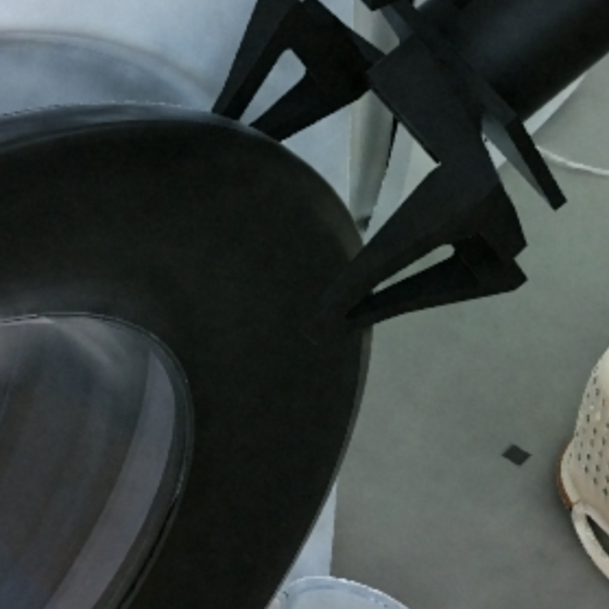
<question>So how far away from us is the point at (258,217) in this picture? A rough figure will do.</question>
<answer>45 cm</answer>
<question>Roughly how far is the point at (485,391) from the point at (258,217) in the actual scene? A rough figure will do.</question>
<answer>71 cm</answer>
<question>Compute the depth of the point at (596,177) in camera coordinates. A rough figure will do.</question>
<answer>130 cm</answer>
<question>From where this photo was taken, how far away is the point at (485,391)? A rough figure will do.</question>
<answer>113 cm</answer>
<question>Is the point at (302,105) set back farther from the camera than the point at (81,147)? Answer yes or no.</question>
<answer>Yes</answer>
<question>Say the depth of the point at (293,108). A rough figure will do.</question>
<answer>49 cm</answer>
